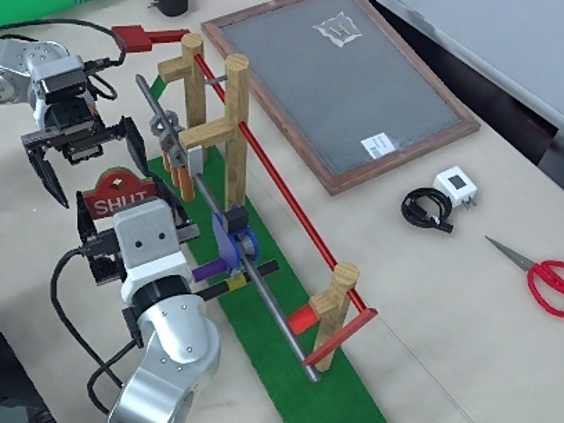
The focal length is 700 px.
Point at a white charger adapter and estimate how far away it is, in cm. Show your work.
Position in the image: (449, 187)
Opposite edges: (442, 172), (474, 207)
Size in the image = sqrt((474 - 442)^2 + (207 - 172)^2) = 47 px
Actual size ≈ 6.6 cm
Distance from the camera = focal length * actual size / size in the image = 700 * 6.6 / 47 = 98.3 cm
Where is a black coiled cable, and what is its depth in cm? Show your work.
Position in the image: (414, 213)
Opposite edges: (402, 203), (450, 212)
Size in the image = sqrt((450 - 402)^2 + (212 - 203)^2) = 49 px
Actual size ≈ 6.7 cm
Distance from the camera = focal length * actual size / size in the image = 700 * 6.7 / 49 = 95.7 cm
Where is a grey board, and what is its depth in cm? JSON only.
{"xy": [314, 100], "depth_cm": 105.8}
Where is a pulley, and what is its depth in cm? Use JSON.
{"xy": [235, 221], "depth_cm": 71.1}
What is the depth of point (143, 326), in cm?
58.7
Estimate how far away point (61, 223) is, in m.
0.93
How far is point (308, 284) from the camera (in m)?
0.91
